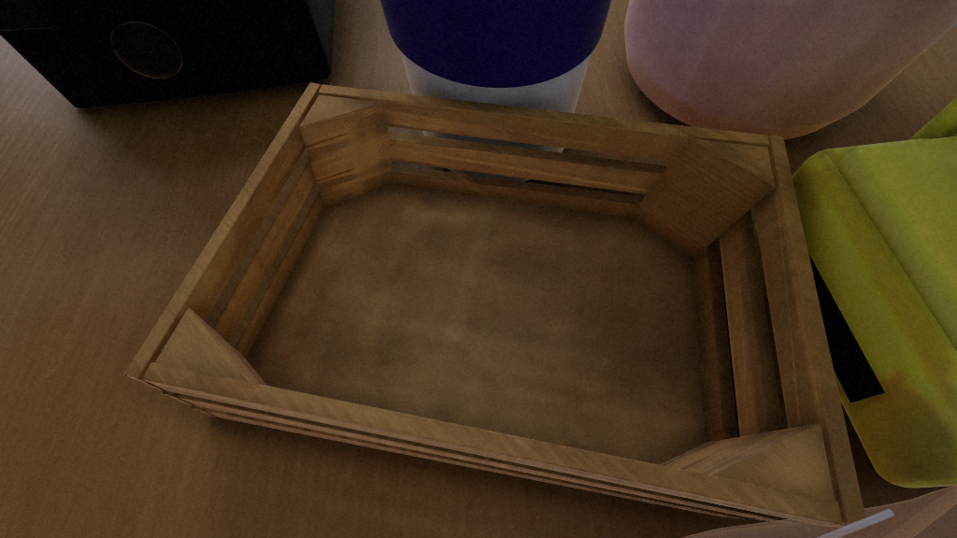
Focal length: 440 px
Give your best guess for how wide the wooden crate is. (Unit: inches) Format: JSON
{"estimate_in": 4.5}
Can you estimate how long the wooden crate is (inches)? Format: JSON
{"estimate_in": 6.7}
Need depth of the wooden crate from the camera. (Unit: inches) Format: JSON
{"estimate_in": 6.3}
